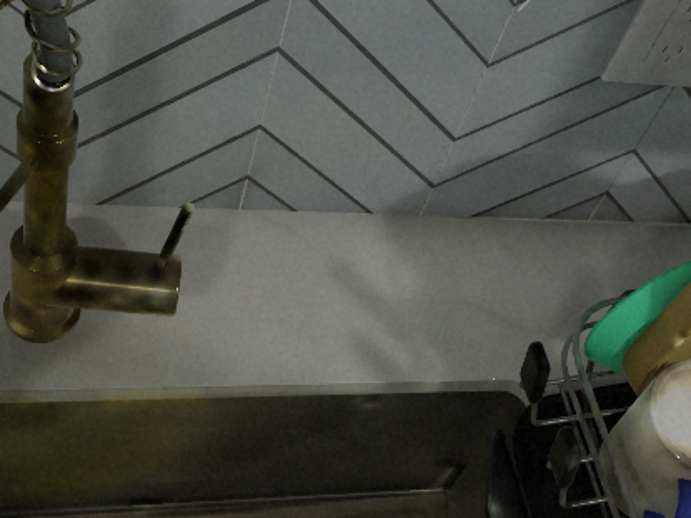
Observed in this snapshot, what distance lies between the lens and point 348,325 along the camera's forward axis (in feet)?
3.059

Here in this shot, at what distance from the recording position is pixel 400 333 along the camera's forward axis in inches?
36.91

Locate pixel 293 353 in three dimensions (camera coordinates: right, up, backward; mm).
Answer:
(-36, -69, -910)

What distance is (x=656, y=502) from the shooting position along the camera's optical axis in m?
0.791

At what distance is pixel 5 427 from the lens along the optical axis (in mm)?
916

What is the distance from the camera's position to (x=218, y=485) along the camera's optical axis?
106.0 cm

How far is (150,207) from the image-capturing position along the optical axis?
953mm

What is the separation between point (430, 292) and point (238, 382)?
0.564 ft

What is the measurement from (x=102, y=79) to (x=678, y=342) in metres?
0.416

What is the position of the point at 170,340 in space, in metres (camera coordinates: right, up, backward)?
(-0.123, -0.057, -0.896)

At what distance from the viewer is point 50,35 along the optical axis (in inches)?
24.31

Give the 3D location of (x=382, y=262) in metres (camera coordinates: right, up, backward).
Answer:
(0.030, -0.002, -0.969)

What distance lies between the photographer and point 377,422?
38.97 inches

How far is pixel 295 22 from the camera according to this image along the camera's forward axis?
2.596 ft
